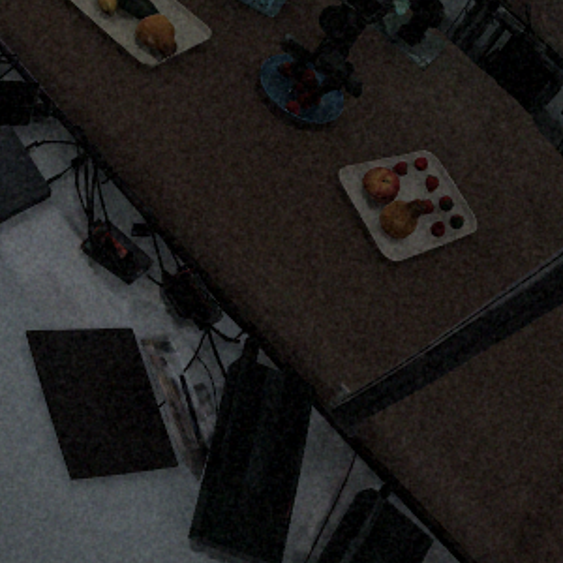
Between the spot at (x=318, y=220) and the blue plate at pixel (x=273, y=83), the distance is 33.9 centimetres.
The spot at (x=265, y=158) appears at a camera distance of 115.7 centimetres.
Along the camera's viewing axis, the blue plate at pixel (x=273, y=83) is 125.8 centimetres out.
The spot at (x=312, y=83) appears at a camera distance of 126.6 centimetres.
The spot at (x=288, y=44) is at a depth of 111.2 centimetres.
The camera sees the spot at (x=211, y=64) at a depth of 121.9 centimetres.
